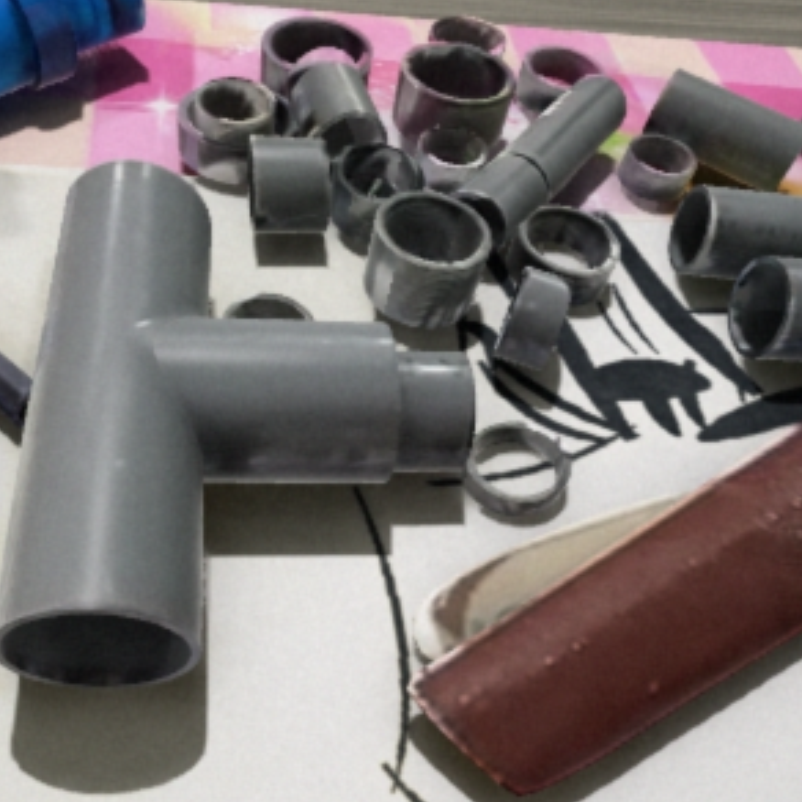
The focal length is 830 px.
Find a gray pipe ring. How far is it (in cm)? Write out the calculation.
Position in the image: (479, 102)
Edge pixels: (395, 91), (513, 96)
Size in pixels = √((513 - 395)² + (96 - 91)²) = 118 px
True size ≈ 3.5 cm
Depth = focal length × true size / size in pixels = 830 × 3.5 / 118 = 24.6 cm
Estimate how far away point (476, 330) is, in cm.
21.5
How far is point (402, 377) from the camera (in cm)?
16.8
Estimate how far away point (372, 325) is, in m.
0.169
